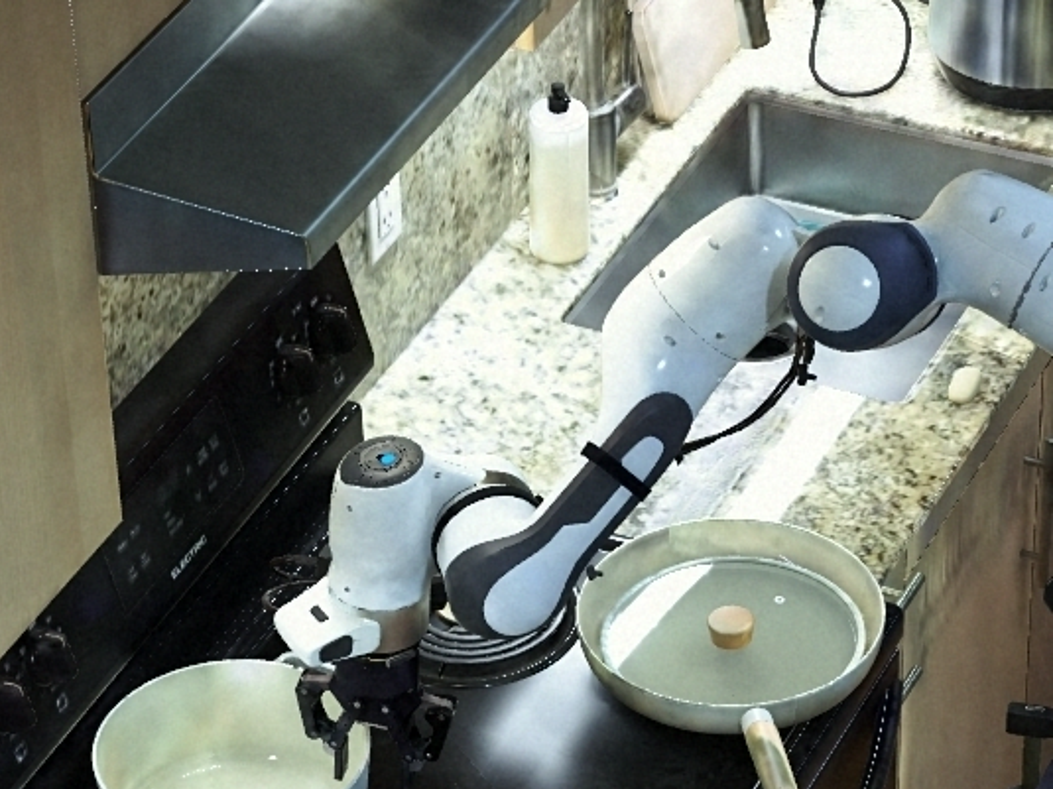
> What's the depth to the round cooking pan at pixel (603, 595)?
14.3 feet
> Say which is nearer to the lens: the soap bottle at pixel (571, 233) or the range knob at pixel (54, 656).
the range knob
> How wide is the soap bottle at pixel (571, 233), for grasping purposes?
0.2 feet
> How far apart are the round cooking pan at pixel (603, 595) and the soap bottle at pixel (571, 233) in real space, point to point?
2.3 feet
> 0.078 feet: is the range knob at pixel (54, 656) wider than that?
yes
